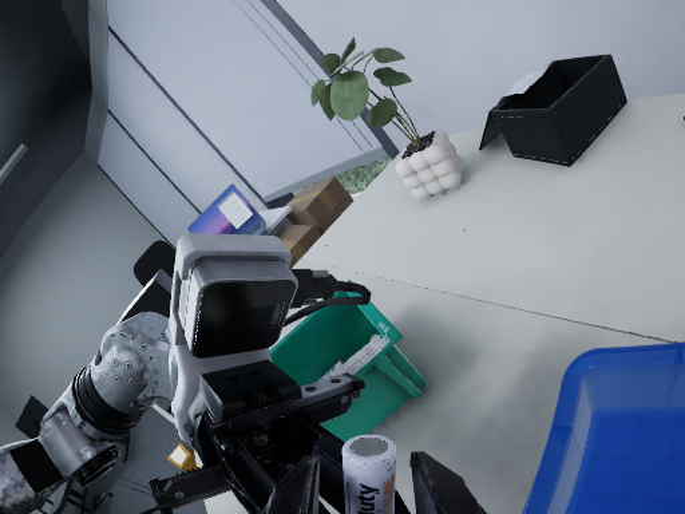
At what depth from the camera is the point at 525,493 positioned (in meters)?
0.144

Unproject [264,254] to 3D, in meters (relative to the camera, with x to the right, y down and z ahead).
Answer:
(-0.032, -0.001, 0.128)

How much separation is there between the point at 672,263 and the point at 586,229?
102 millimetres

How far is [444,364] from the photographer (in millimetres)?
273

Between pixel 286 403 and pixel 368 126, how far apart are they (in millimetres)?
1099

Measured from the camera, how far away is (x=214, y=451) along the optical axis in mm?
109

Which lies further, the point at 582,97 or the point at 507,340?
the point at 582,97

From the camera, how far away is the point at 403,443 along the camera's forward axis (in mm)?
237

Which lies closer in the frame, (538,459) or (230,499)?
(538,459)

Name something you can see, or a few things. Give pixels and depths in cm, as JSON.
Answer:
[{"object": "white battery", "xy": [367, 461], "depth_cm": 6.6}, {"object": "white tissue", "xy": [517, 90], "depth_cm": 37.7}, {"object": "green plant", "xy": [422, 172], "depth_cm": 49.0}, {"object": "black box", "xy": [570, 107], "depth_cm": 30.1}]

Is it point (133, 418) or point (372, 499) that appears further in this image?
point (133, 418)

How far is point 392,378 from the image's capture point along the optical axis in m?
0.242

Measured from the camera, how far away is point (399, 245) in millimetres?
481

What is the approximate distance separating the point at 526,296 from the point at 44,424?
1.488 feet

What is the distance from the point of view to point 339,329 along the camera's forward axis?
342 mm

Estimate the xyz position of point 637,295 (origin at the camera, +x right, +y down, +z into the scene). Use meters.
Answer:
(0.232, 0.030, 0.177)

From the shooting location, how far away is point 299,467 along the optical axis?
67 mm

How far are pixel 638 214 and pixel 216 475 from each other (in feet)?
1.245
